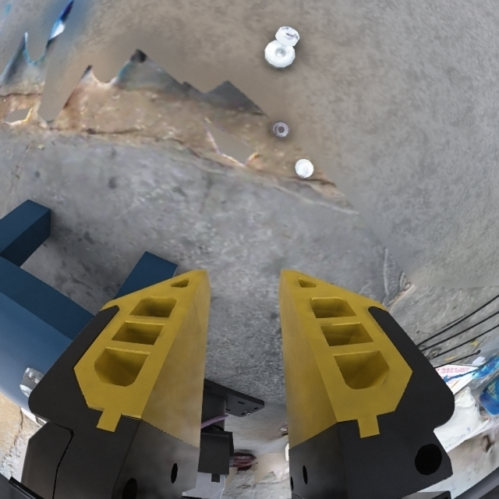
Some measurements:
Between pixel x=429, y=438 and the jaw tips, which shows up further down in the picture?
Pixel x=429, y=438.
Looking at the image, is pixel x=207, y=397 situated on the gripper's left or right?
Left.
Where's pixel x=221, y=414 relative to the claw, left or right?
Left.
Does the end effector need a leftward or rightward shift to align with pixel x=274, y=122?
Right.
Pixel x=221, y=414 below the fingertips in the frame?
Yes.
